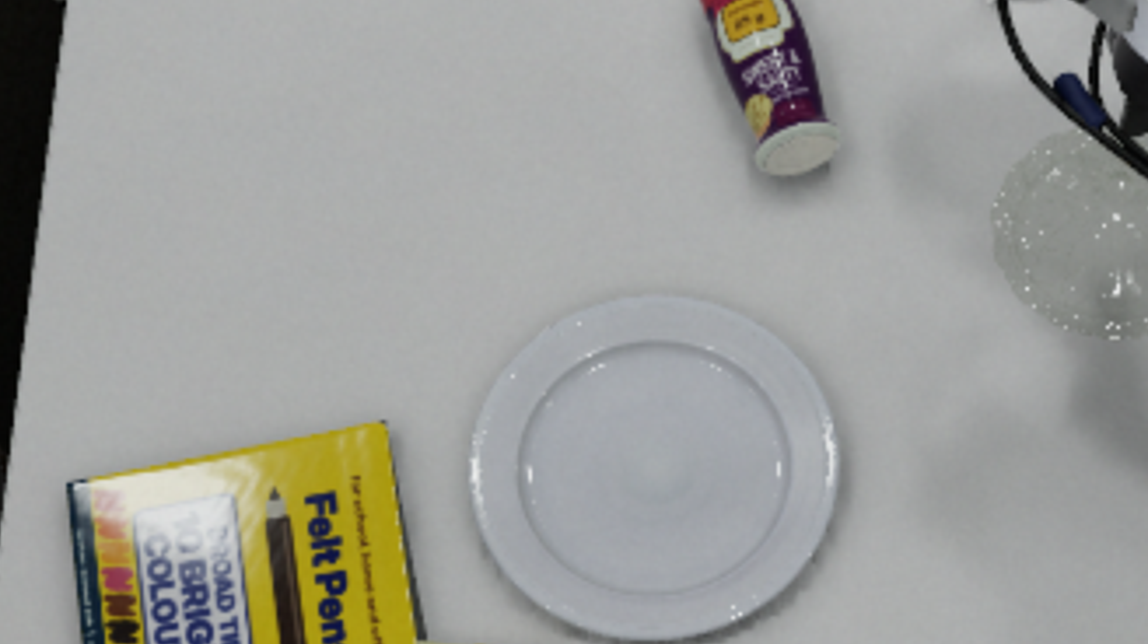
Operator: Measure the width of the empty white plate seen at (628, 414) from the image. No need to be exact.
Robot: Looks like 0.2 m.
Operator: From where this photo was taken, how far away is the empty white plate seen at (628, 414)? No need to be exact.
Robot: Somewhere near 1.4 m.
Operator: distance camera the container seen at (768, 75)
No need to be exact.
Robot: Roughly 1.5 m.
